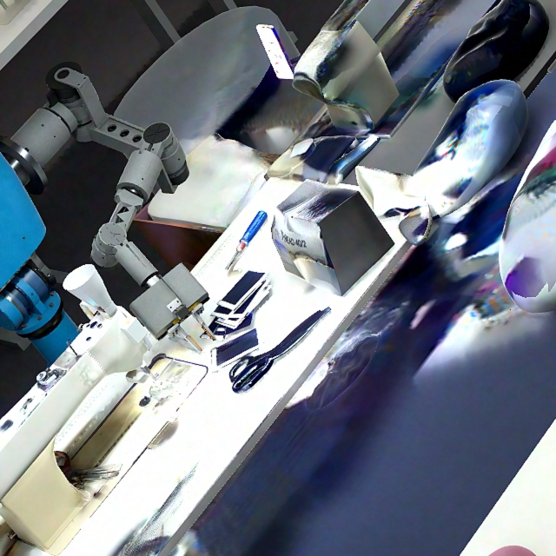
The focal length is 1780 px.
(1) am i right that the spot at pixel (x=211, y=181) is further from camera than the black scissors at (x=239, y=379)
Solution: Yes
(2) Find the distance between the sewing machine at (x=23, y=428) and the camera. (in centimetres) Just the number.
Solution: 333
(3) From the camera, how far is the box at (x=321, y=224)? (in centimetres) Just the number.
Solution: 342
(4) Camera-to-spot at pixel (x=130, y=527) range? (in centimetres) Just the number.
Solution: 329
